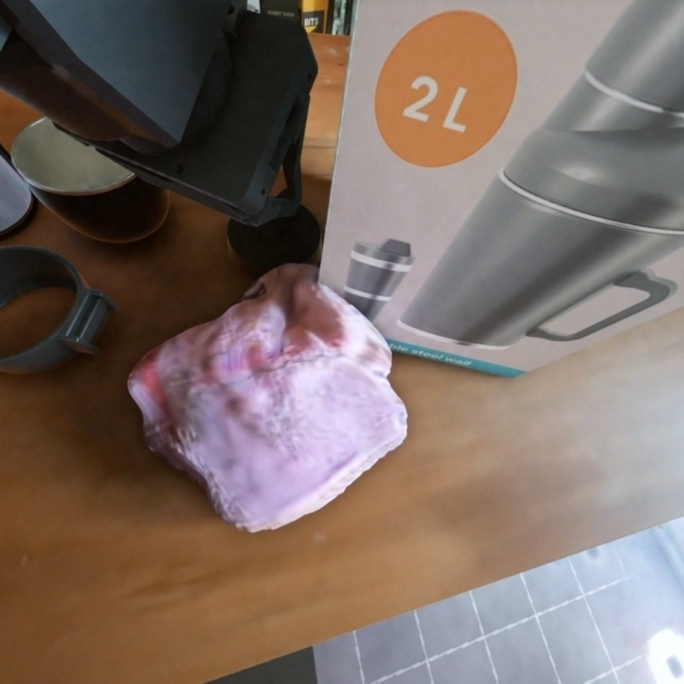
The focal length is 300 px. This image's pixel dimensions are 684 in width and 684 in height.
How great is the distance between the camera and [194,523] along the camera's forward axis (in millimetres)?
169

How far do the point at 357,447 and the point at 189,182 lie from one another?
5.80 inches

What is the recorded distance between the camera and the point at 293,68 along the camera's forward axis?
10.7 centimetres

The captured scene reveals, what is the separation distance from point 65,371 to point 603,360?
0.395 metres

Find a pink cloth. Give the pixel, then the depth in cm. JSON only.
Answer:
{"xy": [280, 449], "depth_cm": 14.6}

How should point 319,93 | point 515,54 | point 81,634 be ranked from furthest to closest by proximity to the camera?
1. point 319,93
2. point 81,634
3. point 515,54

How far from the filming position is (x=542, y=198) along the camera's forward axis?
100 millimetres

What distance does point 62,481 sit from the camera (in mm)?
167

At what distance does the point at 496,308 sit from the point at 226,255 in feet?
0.639

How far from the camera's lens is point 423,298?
16.2 cm

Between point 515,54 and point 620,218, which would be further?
point 620,218

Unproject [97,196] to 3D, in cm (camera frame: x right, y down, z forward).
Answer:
(-14.4, -8.6, 17.9)

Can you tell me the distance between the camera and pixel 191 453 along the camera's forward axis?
14.5 centimetres

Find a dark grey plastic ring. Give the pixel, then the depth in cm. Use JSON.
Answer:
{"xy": [94, 306], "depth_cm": 18.1}

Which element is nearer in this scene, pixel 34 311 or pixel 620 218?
pixel 620 218

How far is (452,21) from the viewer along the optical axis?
6.7 centimetres

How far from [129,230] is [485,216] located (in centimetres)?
22.2

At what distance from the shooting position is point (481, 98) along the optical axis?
3.09 inches

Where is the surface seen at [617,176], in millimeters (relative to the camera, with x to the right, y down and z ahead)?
(81, -49, 89)
